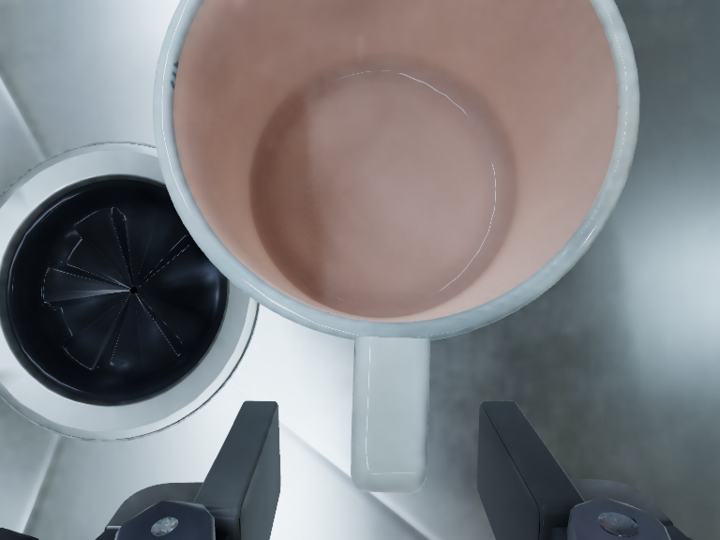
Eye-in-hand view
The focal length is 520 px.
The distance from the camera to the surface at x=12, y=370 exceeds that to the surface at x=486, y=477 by 9.5 cm.
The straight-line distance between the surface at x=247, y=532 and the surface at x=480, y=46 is 14.8 cm.
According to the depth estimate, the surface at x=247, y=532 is 7.7 cm from the camera.
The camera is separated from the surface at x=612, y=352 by 19.0 cm.
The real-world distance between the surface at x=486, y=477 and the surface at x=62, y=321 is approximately 18.8 cm.
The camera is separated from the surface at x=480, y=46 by 16.1 cm.
